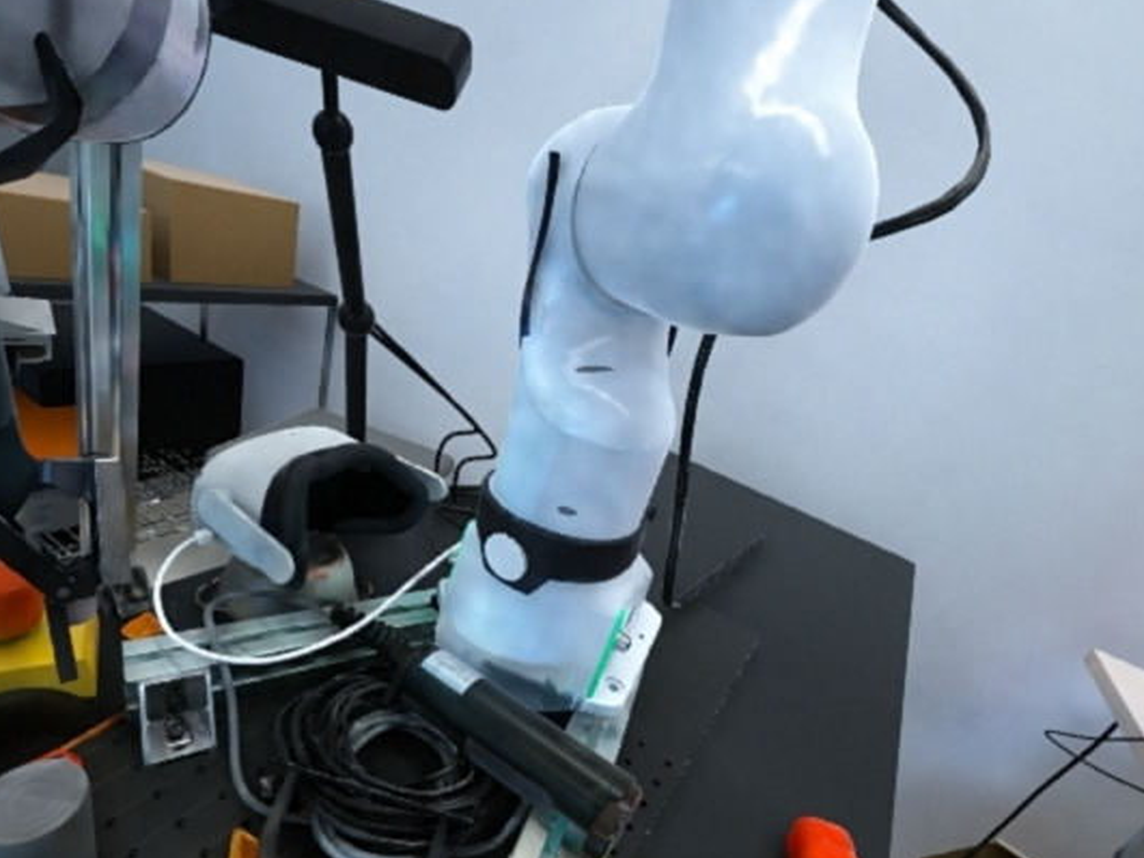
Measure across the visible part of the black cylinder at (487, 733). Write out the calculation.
Real size: about 4.7 cm
Edges: (469, 758), (515, 698)
Size in the image = sqrt((515 - 469)^2 + (758 - 698)^2) = 76 px
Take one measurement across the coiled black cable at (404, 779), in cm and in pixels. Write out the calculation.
Real size: about 15.3 cm
Edges: (311, 688), (479, 853)
Size in the image = sqrt((479 - 311)^2 + (853 - 688)^2) = 235 px
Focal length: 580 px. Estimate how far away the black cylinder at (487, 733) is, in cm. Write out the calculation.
Distance = focal length * real size / size in the image = 580 * 4.7 / 76 = 35.9 cm
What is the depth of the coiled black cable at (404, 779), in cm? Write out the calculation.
Distance = focal length * real size / size in the image = 580 * 15.3 / 235 = 37.8 cm
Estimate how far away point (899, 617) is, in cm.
84.7
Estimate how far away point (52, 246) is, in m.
1.111
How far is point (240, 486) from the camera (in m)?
0.452
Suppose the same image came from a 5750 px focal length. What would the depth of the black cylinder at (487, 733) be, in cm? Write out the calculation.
Distance = focal length * real size / size in the image = 5750 * 4.7 / 76 = 355.6 cm
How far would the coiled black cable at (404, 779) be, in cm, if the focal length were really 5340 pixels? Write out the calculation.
Distance = focal length * real size / size in the image = 5340 * 15.3 / 235 = 347.7 cm
